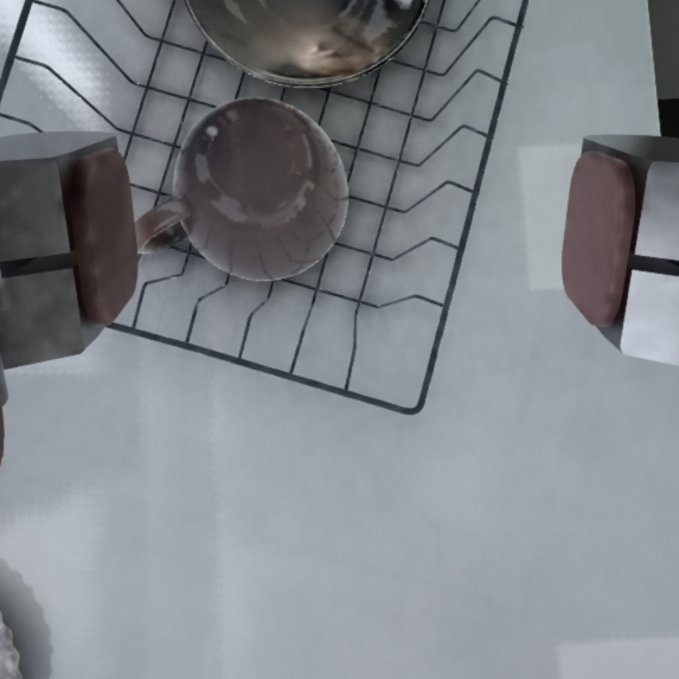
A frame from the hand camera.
How far is point <539, 404> from me, looking through this camera?
[A] 0.11 m [B] 0.22 m [C] 0.43 m
C
Which of these two is further from the camera: point <82, 147>, the brown cup @ <273, 193>?
[A] point <82, 147> [B] the brown cup @ <273, 193>
B
Depth reading at point <117, 536>?
[A] 0.28 m [B] 0.42 m [C] 0.19 m [D] 0.62 m
B
What distance separates point <518, 270> from the brown cup @ <273, 193>?
[A] 0.17 m [B] 0.04 m [C] 0.08 m [D] 0.02 m
A
How far is point <117, 536> from point <539, 404>?
[A] 0.07 m [B] 0.03 m [C] 0.27 m [D] 0.14 m
C
Find the distance between point <268, 663> and the camera.
[A] 1.70 m [B] 0.84 m [C] 0.41 m [D] 3.45 m
C
